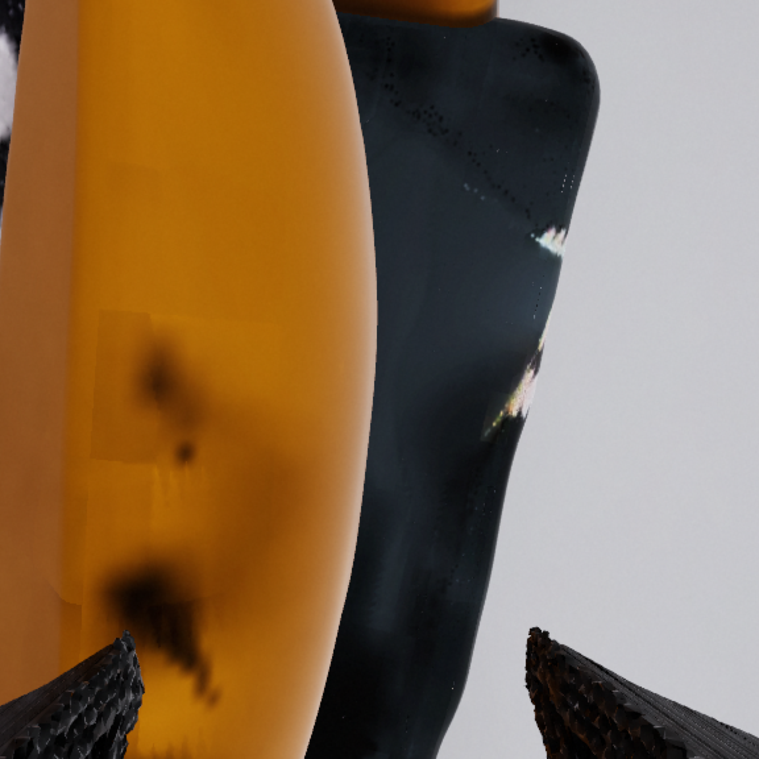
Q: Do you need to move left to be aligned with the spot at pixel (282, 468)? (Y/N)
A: Y.
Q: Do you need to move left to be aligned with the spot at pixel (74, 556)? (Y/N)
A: Y.
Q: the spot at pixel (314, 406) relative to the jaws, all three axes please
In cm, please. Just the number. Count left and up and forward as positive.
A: (0.5, 3.3, 9.2)
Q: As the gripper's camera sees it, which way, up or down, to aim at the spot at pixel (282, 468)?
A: up
